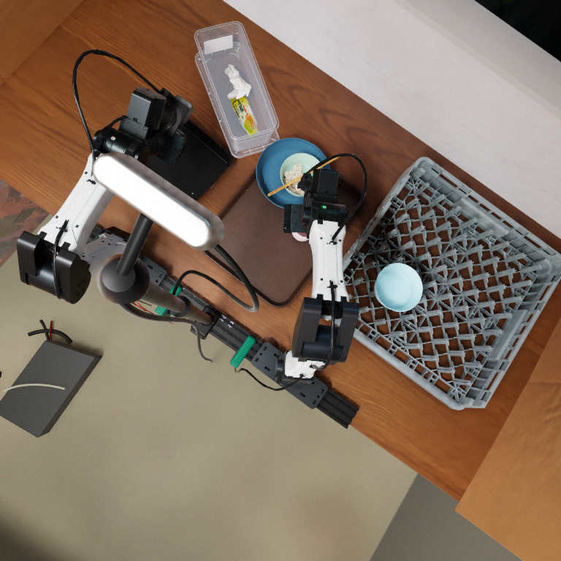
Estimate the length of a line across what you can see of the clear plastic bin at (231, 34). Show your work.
True span ≈ 33.1 cm
Edges: (216, 25), (259, 145)
Span in pixels = √((259 − 216)² + (145 − 25)²) = 127 px
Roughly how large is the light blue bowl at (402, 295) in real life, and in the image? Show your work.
True span ≈ 11.6 cm
Edges: (377, 276), (420, 298)
Span in pixels = √((420 − 377)² + (298 − 276)²) = 48 px
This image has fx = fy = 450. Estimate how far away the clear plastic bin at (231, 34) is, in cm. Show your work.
Distance from the camera = focal length × true span / span in pixels = 450 × 33.1 / 127 = 117.3 cm
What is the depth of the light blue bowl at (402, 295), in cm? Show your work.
Distance from the camera = focal length × true span / span in pixels = 450 × 11.6 / 48 = 108.8 cm
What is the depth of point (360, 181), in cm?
126.9
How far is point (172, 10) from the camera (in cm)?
128.2
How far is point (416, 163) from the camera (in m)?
1.184
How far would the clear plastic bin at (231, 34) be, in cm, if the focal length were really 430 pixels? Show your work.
Distance from the camera = focal length × true span / span in pixels = 430 × 33.1 / 127 = 112.1 cm
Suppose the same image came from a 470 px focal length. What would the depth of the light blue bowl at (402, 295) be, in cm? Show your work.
Distance from the camera = focal length × true span / span in pixels = 470 × 11.6 / 48 = 113.6 cm
